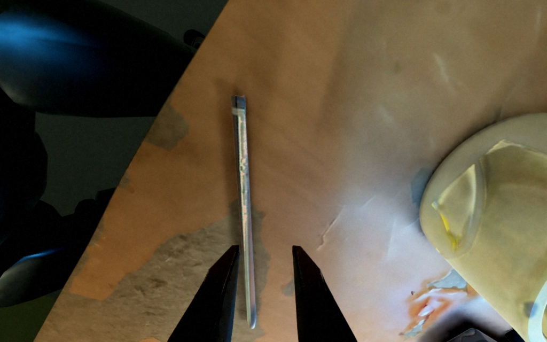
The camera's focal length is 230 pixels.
<question>Estimate how far from the lens the thin metal rod at x=237, y=139 is. Answer in centimeters. Digits only.</question>
<answer>11.5</answer>
<question>Estimate how far from the lens point x=28, y=133 is. Answer in centimeters. Digits only.</question>
<answer>19.5</answer>
<question>Estimate how far from the lens point x=343, y=333 is. Answer in centimeters. Digits only.</question>
<answer>7.1</answer>
<question>Estimate how far from the lens point x=206, y=319 is. Answer in centimeters. Digits only.</question>
<answer>6.9</answer>
<question>Estimate how far from the lens point x=58, y=216 is. Answer in centimeters. Digits only.</question>
<answer>27.6</answer>
<question>Estimate how far from the lens point x=466, y=274 is. Answer in centimeters. Digits only.</question>
<answer>11.8</answer>
